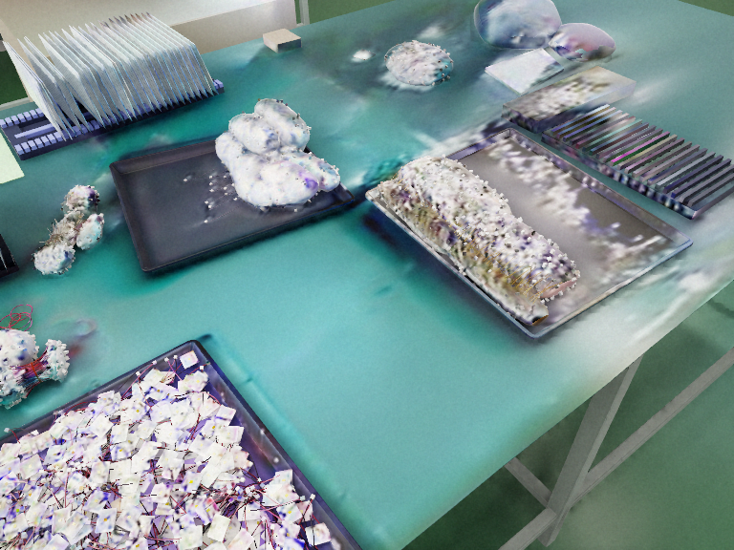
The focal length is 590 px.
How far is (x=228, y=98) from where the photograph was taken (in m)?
1.378

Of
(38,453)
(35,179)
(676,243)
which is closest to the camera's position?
(38,453)

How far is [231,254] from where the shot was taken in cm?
97.1

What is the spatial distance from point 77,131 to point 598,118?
1090 mm

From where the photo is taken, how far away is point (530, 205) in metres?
1.048

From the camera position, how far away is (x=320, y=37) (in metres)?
1.640

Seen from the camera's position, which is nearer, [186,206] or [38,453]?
[38,453]

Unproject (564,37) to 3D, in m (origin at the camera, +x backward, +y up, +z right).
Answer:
(-1.504, 0.607, 0.504)

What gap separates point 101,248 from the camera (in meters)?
0.987

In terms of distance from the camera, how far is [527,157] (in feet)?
3.823

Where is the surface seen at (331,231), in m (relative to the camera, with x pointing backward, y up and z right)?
(-1.011, 0.075, -0.062)

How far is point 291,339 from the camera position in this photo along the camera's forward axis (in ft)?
2.737

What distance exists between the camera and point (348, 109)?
4.368 ft

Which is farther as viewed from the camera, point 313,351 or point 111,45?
point 111,45

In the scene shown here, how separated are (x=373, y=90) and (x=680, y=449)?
128.1 centimetres

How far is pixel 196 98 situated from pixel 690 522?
5.242 feet

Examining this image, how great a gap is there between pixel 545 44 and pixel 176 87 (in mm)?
934
